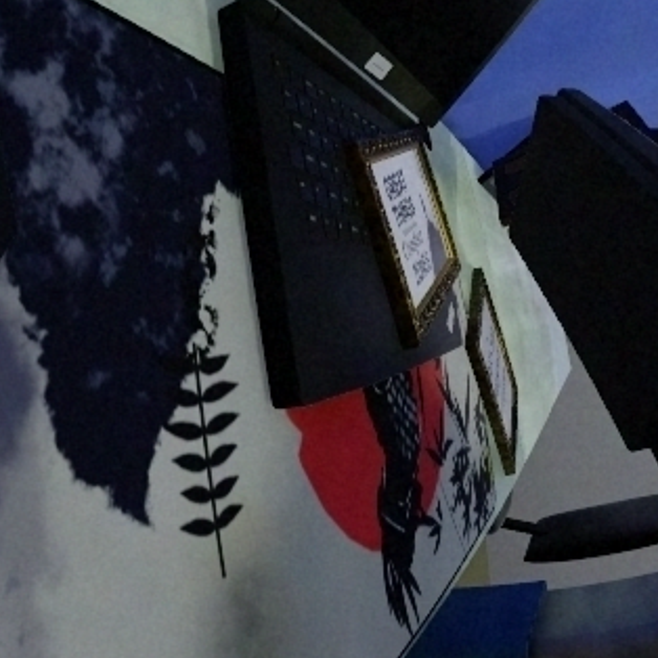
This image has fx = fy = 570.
What is the depth value of the point at (59, 422)? Answer in a sentence.

The depth is 17.5cm.

What is the depth value of the point at (91, 451)? Answer in a sentence.

The depth is 18.5cm.

What is the depth value of the point at (246, 539)? Answer in a sentence.

The depth is 25.4cm.

What is the depth value of the point at (260, 72)? Answer in a sentence.

The depth is 29.6cm.

What is the depth value of the point at (45, 82)? Answer in a sentence.

The depth is 17.9cm.

What is the depth value of the point at (164, 487)? Answer in a sentence.

The depth is 21.4cm.

What's the camera depth reading for the point at (202, 338)? Answer in a sentence.

I'd say 24.9cm.

